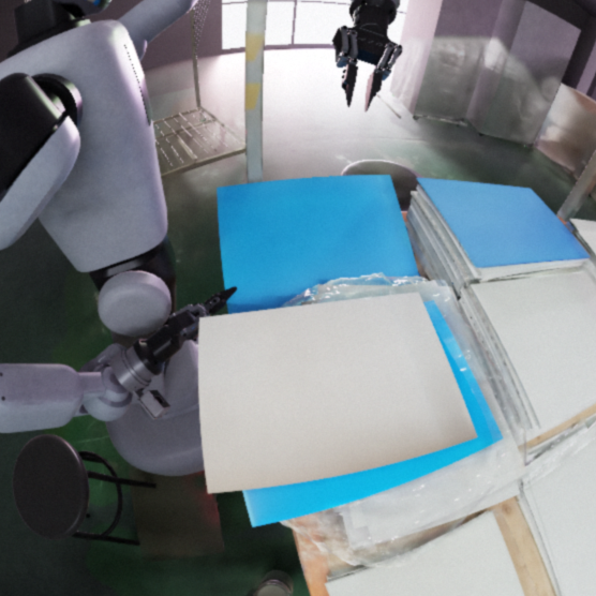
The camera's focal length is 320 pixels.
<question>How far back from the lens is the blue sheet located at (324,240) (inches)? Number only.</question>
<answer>23</answer>
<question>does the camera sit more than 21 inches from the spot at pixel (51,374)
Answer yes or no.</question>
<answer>no</answer>
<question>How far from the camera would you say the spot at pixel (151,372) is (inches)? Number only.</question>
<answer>19</answer>
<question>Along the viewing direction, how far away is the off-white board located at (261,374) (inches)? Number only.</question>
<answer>17</answer>
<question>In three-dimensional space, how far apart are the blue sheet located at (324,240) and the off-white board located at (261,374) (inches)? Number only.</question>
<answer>11</answer>
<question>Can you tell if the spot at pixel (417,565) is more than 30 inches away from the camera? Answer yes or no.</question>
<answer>no</answer>
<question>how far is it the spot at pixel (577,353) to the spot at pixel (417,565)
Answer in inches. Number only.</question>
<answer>16</answer>
